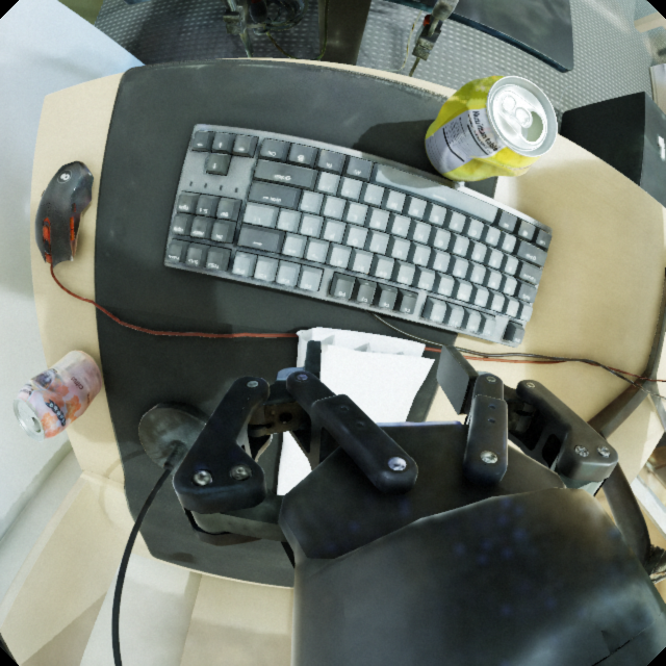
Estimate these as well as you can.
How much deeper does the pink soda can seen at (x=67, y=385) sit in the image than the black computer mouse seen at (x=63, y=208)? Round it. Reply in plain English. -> The pink soda can seen at (x=67, y=385) is farther by 0.04 m.
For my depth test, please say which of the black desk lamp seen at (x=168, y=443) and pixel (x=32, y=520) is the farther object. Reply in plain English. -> Farther: pixel (x=32, y=520)
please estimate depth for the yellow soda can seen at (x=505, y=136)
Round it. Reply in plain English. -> Approximately 0.14 m.
